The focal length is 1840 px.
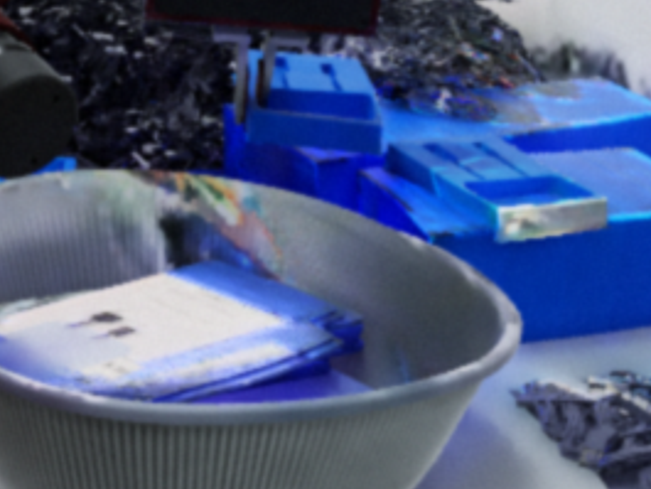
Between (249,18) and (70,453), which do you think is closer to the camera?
(70,453)

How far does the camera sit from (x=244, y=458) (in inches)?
38.65

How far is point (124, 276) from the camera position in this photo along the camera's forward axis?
1272 mm

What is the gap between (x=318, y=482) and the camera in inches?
39.96

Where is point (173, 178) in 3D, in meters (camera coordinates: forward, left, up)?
(1.274, 0.104, 0.045)

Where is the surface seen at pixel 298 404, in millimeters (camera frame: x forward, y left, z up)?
(963, 14, -83)

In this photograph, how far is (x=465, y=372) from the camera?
3.352 feet

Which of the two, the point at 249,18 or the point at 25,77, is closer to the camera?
the point at 25,77

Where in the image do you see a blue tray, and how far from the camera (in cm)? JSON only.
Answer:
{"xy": [497, 160], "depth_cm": 139.3}

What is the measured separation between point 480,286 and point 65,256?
29.0cm

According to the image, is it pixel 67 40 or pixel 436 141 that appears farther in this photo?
pixel 67 40

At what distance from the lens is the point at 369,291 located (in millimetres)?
1235

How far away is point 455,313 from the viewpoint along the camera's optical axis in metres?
1.18

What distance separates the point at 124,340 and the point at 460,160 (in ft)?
1.19

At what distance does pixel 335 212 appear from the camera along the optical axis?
4.106 feet

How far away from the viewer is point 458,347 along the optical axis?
116.3 centimetres

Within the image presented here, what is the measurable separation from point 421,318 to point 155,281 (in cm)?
17.7

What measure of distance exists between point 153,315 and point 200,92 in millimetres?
490
